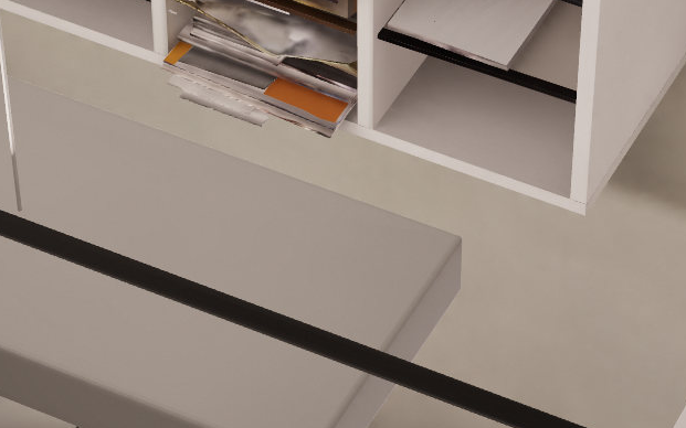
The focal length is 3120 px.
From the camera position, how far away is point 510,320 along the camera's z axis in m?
3.90

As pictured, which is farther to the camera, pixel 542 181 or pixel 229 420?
pixel 542 181

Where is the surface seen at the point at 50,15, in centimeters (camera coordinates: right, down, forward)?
(-32.2, -21.8, 343.6)

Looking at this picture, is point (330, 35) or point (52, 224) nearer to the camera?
point (52, 224)

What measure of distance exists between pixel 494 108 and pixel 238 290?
4.941 ft

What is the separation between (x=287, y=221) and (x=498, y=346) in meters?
2.07

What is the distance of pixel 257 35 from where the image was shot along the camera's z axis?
3311 millimetres

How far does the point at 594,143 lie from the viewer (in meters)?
3.18

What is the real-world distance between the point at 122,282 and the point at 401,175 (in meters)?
1.97

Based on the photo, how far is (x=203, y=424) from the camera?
177.5 cm

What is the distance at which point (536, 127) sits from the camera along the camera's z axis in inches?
130.27

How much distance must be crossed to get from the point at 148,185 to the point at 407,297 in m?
0.18

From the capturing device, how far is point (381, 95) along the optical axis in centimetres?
329.6

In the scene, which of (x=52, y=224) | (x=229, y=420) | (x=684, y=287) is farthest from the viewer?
(x=684, y=287)

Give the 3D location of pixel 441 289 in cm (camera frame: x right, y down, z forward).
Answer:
(5.9, 4.5, 187.4)

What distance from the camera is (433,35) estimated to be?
319.5 cm

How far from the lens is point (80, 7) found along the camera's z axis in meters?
3.45

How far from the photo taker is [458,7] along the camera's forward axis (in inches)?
127.03

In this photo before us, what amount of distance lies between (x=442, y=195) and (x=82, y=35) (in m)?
0.58

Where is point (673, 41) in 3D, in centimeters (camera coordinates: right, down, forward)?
(35.3, -18.5, 332.7)

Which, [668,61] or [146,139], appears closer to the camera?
[146,139]

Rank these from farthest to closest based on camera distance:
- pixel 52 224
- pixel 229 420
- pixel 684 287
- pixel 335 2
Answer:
pixel 684 287, pixel 335 2, pixel 52 224, pixel 229 420

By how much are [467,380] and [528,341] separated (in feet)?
0.46
